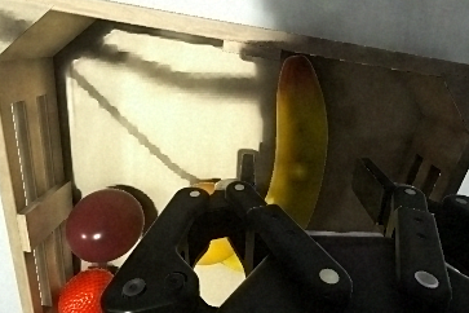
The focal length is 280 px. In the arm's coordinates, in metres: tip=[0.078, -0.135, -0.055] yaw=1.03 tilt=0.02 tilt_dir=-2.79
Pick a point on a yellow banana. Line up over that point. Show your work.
Yellow banana: at (293, 96)
Going straight down, the gripper lands at: (300, 162)
Gap right in the picture ~ -0.007 m
Gap up in the picture ~ 0.040 m
Picture right, in the arm's axes = (cos(yaw), sin(yaw)) = (cos(1.03), sin(1.03)) = (0.515, 0.857)
Picture up, in the arm's axes = (-sin(yaw), cos(yaw)) = (-0.857, 0.515)
Move = gap right * picture right + gap up * picture up = -0.007 * (0.515, 0.857) + 0.040 * (-0.857, 0.515) = (-0.038, 0.015) m
Target = tip + move = (0.078, -0.135) + (-0.038, 0.015) = (0.040, -0.120) m
Distance to move = sqrt((-0.038)**2 + 0.015**2) = 0.041 m
Lined up already (within 0.02 m)? 0.041 >= 0.02, so no
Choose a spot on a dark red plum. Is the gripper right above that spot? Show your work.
Dark red plum: at (101, 211)
Going straight down, the gripper lands at: (300, 162)
Gap right in the picture ~ -0.133 m
Gap up in the picture ~ -0.043 m
Picture right, in the arm's axes = (cos(yaw), sin(yaw)) = (cos(1.03), sin(1.03)) = (0.515, 0.857)
Picture up, in the arm's axes = (-sin(yaw), cos(yaw)) = (-0.857, 0.515)
Move = gap right * picture right + gap up * picture up = -0.133 * (0.515, 0.857) + (-0.043) * (-0.857, 0.515) = (-0.032, -0.136) m
Target = tip + move = (0.078, -0.135) + (-0.032, -0.136) = (0.046, -0.271) m
Distance to move = sqrt((-0.032)**2 + (-0.136)**2) = 0.140 m
Lined up (within 0.02 m)? 0.140 >= 0.02, so no
